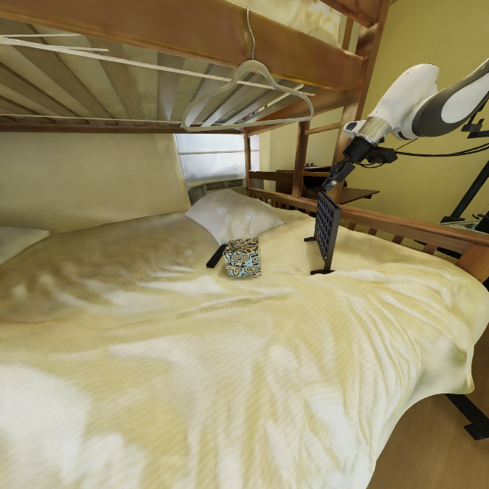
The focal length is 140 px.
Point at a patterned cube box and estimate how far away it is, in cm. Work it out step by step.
Position in the image: (243, 263)
Endpoints: (223, 259), (261, 256)
Span in the image = √((261 − 223)² + (259 − 256)²) = 38 px
True span ≈ 13.8 cm
Distance = focal length × true span ÷ span in the image = 140 × 13.8 ÷ 38 = 50.8 cm
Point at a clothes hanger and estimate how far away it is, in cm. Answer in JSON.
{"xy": [248, 65], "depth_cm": 39.7}
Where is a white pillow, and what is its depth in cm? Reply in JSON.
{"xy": [215, 207], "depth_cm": 86.9}
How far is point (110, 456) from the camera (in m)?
0.203
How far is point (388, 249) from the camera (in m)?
0.585
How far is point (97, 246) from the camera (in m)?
0.751
